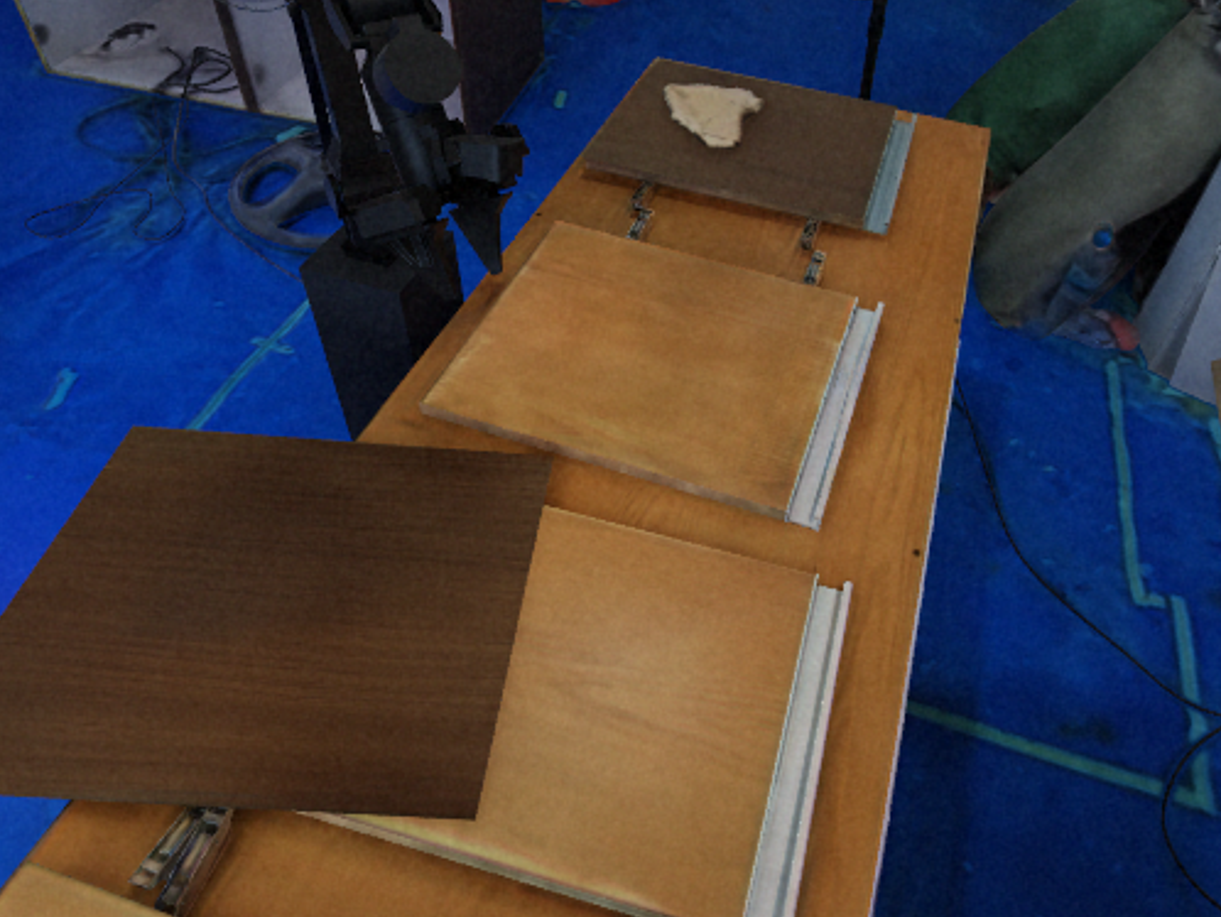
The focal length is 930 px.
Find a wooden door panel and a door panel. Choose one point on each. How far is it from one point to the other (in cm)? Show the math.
Wooden door panel: pixel (597, 795), depth ≈ 71.6 cm
Door panel: pixel (775, 163), depth ≈ 139.3 cm
Offset across the image ≈ 65.8 cm
Depth offset = 139.3 − 71.6 = 67.7 cm
Distance = √(offset across the image² + depth offset²) = √(65.8² + 67.7²) = 94.4 cm
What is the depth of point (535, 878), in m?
0.67
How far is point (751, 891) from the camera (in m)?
0.68
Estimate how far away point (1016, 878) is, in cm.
132.4
